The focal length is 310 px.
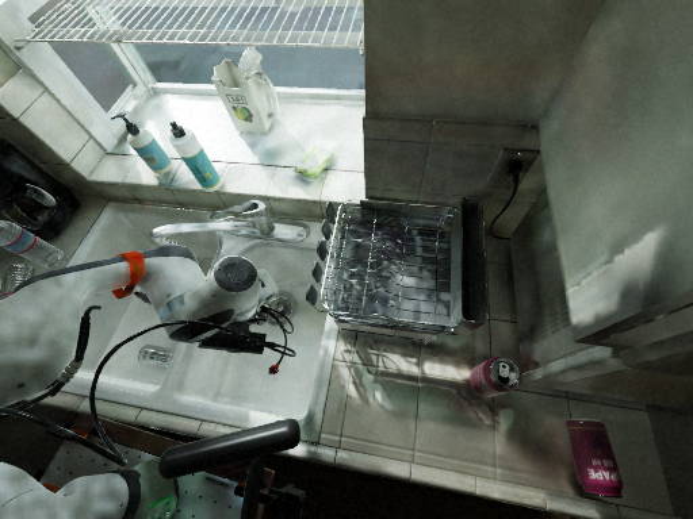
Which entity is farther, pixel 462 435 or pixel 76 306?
pixel 462 435

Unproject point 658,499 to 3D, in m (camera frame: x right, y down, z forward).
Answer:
(0.580, 0.447, 0.580)

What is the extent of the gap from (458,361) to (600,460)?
0.932 feet

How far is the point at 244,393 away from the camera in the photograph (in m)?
0.90

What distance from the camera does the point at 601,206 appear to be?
1.186 feet

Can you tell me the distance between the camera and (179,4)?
81.2 centimetres

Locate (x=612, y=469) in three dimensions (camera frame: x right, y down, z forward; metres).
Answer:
(0.472, 0.374, 0.554)

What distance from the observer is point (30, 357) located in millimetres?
326

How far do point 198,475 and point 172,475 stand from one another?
54.2 centimetres

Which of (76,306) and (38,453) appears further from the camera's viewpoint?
(38,453)

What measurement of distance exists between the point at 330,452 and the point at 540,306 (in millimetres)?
525

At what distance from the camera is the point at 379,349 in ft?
2.45

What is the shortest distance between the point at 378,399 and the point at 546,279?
43.1 cm

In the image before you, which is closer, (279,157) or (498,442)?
(498,442)

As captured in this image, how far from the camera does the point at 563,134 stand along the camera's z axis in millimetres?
467

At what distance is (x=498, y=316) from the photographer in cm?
76.4

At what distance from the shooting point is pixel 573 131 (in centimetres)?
44.2
